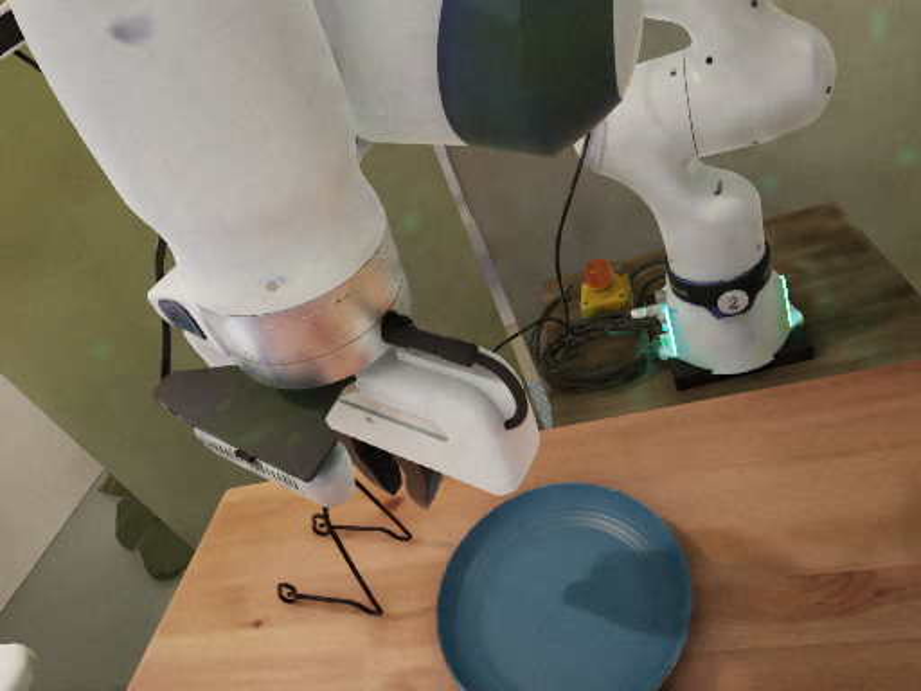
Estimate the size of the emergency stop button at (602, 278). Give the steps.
Real size ≈ 8.3 cm
Edges: (599, 259), (608, 312)
Size in pixels = sqrt((608 - 599)^2 + (312 - 259)^2) = 54 px
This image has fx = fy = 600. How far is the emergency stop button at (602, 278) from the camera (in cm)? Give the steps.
Depth = focal length * real size / size in pixels = 600 * 8.3 / 54 = 92.2 cm
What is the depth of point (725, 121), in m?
0.581
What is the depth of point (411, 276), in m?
1.223
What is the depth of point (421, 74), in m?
0.217
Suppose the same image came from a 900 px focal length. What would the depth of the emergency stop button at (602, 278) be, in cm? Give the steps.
Depth = focal length * real size / size in pixels = 900 * 8.3 / 54 = 138.3 cm
